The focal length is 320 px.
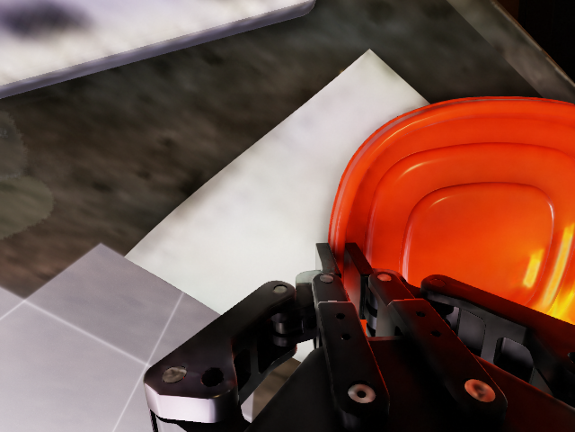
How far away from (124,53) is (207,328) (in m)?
0.113

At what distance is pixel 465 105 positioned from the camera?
14.1cm

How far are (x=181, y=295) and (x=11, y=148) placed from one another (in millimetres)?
112

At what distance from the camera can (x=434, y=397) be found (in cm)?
7.5

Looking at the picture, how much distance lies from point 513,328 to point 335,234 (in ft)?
0.261

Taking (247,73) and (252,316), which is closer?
(252,316)

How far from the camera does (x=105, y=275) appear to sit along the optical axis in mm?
181

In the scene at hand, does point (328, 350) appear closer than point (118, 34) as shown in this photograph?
Yes

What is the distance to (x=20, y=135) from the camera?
0.515ft

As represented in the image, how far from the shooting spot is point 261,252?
0.584ft

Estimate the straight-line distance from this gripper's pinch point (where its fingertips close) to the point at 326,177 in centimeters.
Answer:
4.4

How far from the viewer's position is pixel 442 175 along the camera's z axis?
0.517 ft

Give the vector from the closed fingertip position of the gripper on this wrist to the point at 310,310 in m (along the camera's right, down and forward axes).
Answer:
(-0.017, 0.011, -0.052)

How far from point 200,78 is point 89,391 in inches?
7.92

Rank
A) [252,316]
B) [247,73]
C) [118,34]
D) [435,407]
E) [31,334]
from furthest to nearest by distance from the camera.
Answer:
[31,334], [247,73], [118,34], [252,316], [435,407]

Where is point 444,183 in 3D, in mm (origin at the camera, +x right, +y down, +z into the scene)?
(77, -16, 159)

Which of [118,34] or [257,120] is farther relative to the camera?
[257,120]

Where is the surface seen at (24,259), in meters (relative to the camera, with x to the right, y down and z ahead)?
(-0.143, 0.024, 0.176)

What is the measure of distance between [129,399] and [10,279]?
0.101 m

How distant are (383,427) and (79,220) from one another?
171 millimetres

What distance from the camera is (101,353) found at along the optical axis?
19.5cm

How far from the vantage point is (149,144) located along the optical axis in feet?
0.529

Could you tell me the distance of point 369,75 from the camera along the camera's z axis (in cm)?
15.4

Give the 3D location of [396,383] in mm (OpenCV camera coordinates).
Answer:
(27, 41, 79)

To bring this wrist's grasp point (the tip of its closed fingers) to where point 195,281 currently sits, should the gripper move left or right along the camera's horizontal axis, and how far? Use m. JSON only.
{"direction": "left", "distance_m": 0.077}

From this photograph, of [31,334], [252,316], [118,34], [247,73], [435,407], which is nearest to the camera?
[435,407]

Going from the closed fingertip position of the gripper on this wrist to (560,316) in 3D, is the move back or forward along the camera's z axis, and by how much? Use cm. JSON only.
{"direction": "forward", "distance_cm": 2.0}
